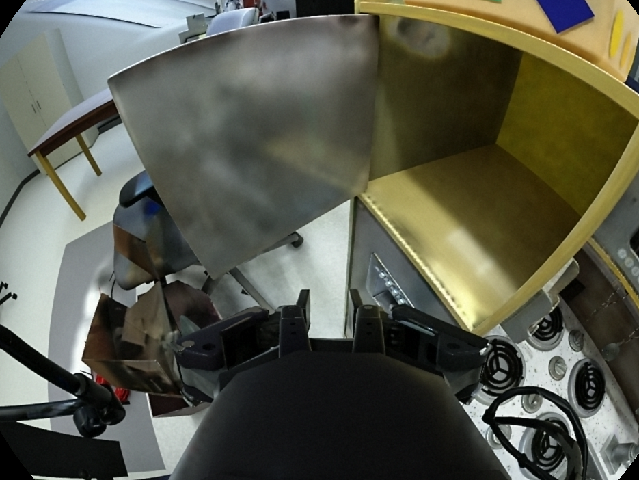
Question: Please tell me the depth of the spot at x=158, y=110 as seen from the camera.
Answer: 145 mm

Question: The fridge door located at x=212, y=132 and the open cardboard box located at x=129, y=342: which of them is farther from the lens?
Answer: The open cardboard box

Question: What depth does the camera see the spot at x=381, y=33 at?
Answer: 221 mm

Question: depth from camera for the spot at x=553, y=171
Answer: 359 mm

Question: i need the depth for the spot at x=506, y=61
Answer: 306 mm

Question: Tell me the distance between the camera and the spot at x=466, y=280.
Answer: 275 mm

